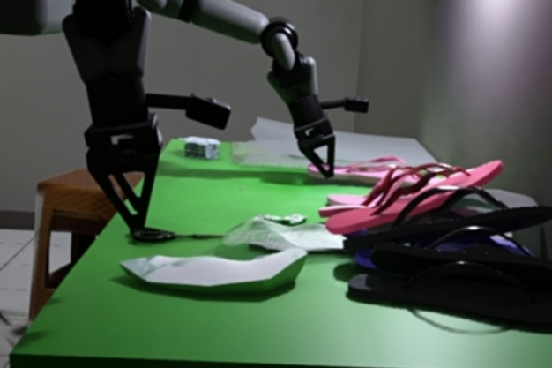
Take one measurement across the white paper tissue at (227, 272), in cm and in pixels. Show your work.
Physical size ≈ 17.9 cm
Opposite edges: (139, 278), (302, 268)
Apparent size = √((302 - 139)² + (278 - 268)²) = 163 px
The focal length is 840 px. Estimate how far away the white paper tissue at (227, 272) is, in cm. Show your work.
Depth = focal length × physical size / apparent size = 840 × 17.9 / 163 = 92.2 cm
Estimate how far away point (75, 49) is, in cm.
82.7
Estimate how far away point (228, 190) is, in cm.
142.2
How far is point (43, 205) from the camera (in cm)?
213.4
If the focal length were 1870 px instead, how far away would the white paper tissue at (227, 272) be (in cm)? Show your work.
Depth = focal length × physical size / apparent size = 1870 × 17.9 / 163 = 205.4 cm
